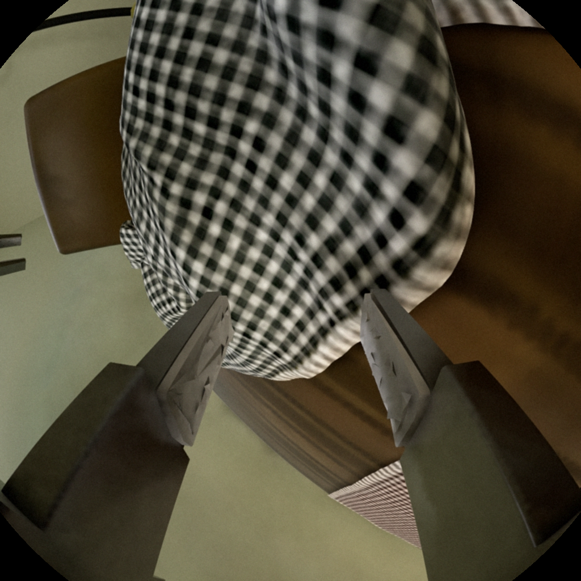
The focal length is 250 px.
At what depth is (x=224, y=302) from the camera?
0.066 meters

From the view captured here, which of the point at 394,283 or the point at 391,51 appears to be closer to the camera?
the point at 391,51

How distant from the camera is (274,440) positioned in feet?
1.154

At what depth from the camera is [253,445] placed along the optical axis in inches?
16.85

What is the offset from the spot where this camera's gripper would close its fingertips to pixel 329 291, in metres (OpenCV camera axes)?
(0.012, -0.007, 0.018)

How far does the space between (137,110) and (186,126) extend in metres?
0.026

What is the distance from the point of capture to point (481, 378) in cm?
2.5

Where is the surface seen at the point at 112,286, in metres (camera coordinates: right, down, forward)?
(-0.626, -0.015, 0.731)

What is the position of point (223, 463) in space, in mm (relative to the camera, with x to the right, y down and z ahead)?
(-127, 330, 391)

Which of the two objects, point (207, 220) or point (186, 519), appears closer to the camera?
point (207, 220)

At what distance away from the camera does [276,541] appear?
0.922 feet

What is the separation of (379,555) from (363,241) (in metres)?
0.546

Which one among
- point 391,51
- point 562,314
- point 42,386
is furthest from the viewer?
point 42,386

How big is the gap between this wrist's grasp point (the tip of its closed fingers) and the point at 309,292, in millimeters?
32

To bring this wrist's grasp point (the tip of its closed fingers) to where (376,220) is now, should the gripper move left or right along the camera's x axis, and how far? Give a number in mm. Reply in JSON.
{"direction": "right", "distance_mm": 20}

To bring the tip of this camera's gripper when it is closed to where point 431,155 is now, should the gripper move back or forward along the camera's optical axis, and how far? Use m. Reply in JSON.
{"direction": "back", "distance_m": 0.033}

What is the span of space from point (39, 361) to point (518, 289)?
93.1 cm

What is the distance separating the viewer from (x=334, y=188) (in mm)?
66

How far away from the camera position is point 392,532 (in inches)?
9.83

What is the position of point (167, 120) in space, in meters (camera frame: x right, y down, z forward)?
(-0.045, -0.062, 0.070)

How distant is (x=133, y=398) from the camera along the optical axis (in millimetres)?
27

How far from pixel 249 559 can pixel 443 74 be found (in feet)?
1.815

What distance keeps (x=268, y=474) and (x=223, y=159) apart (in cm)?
49.7

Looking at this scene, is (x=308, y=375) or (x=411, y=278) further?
(x=308, y=375)

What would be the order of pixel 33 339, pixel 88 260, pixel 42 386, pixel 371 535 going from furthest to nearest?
pixel 88 260 → pixel 33 339 → pixel 42 386 → pixel 371 535

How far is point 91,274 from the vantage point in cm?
76.8

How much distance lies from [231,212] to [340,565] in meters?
0.544
